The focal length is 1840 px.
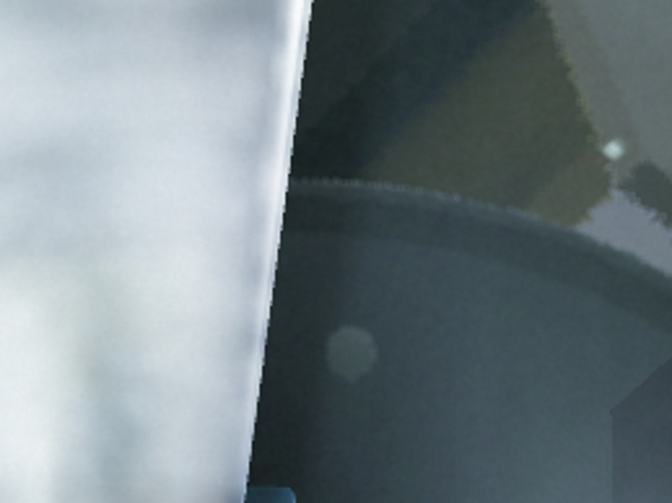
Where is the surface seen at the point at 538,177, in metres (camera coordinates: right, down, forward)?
(0.024, -0.009, 0.219)

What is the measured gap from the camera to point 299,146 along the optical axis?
0.702 ft

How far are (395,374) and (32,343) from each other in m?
0.130

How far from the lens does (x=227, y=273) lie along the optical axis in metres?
0.102

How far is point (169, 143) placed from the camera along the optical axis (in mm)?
94

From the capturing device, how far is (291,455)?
23.8 centimetres

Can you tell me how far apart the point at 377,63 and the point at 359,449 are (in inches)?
2.18

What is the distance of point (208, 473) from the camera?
118 mm

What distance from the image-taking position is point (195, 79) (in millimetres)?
90

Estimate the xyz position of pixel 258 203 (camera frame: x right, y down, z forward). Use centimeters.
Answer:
(-0.4, -0.3, 9.7)

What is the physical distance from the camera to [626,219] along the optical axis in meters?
0.223

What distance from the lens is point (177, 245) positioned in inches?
3.94

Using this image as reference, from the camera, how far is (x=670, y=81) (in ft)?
0.700

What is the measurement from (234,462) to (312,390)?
4.58 inches

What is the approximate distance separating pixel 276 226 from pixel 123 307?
0.011 metres

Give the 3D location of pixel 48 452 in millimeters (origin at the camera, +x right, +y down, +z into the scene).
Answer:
(-18, 13, 115)

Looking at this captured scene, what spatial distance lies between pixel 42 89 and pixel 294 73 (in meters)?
0.012
